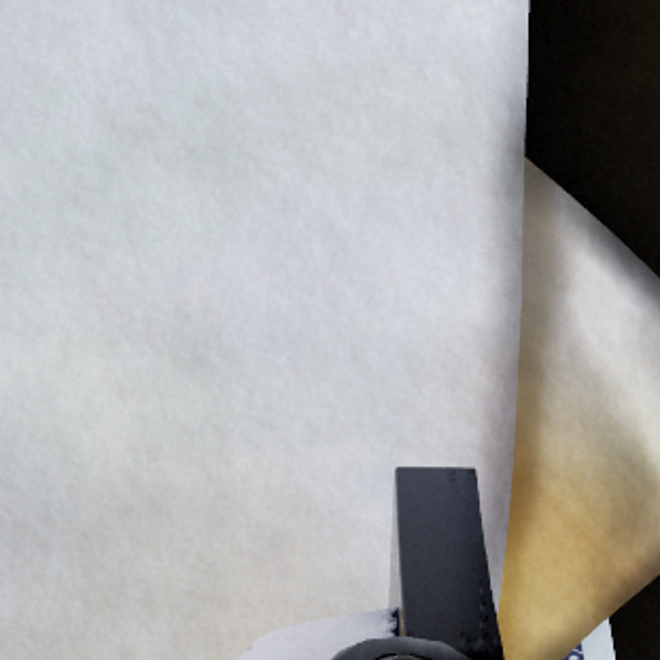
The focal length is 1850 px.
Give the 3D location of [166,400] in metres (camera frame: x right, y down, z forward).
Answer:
(-0.021, 0.009, 0.243)

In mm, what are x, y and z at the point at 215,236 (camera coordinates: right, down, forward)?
(-15, -12, 235)

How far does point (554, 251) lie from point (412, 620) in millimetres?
111

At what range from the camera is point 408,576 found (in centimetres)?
14.5

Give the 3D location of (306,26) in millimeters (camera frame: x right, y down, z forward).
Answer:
(-3, -38, 229)

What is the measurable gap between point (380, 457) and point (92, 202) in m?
0.051

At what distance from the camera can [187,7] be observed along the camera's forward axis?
0.227 metres

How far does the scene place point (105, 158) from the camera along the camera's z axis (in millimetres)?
233

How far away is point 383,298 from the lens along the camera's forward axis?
0.240m

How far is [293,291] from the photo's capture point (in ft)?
0.785

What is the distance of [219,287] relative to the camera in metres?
0.239

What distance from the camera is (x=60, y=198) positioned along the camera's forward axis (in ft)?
0.769

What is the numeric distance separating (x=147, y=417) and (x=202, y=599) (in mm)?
27

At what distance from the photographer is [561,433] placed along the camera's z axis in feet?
0.818

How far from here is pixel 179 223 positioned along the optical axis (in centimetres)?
23.5
